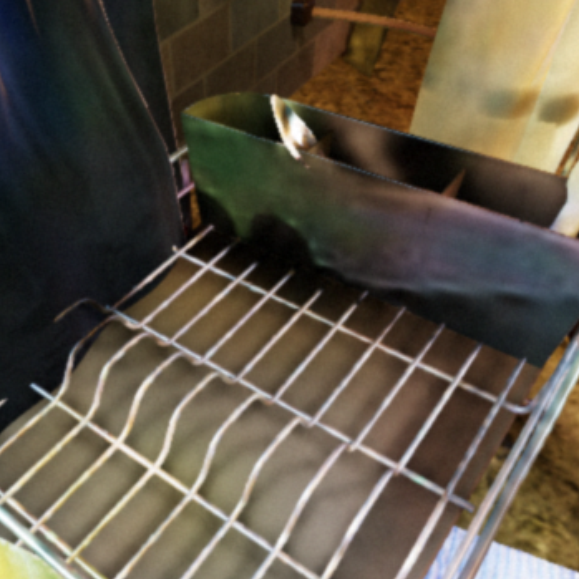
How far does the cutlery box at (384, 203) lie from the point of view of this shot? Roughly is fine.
16 inches

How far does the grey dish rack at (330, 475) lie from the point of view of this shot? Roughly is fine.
14 inches

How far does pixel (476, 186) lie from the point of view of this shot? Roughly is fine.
16 inches

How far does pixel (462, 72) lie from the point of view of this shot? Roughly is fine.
21 inches

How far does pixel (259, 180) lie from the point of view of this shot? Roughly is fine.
18 inches

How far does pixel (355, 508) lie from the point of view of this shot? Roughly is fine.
13 inches

